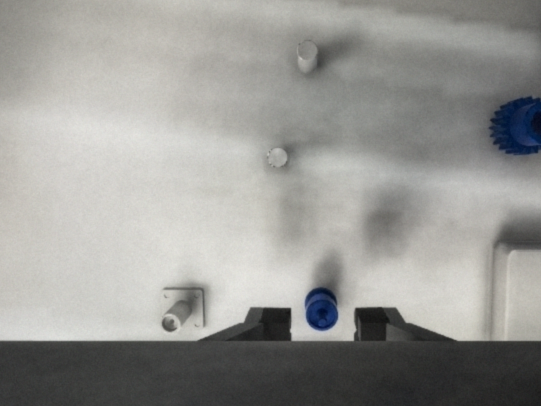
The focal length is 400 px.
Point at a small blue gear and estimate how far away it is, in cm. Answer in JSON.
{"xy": [512, 126], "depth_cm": 15.0}
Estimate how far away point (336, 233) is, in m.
0.166
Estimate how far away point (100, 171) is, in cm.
16.5
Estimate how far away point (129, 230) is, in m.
0.167
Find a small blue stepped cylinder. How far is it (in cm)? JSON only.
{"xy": [321, 304], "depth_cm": 15.5}
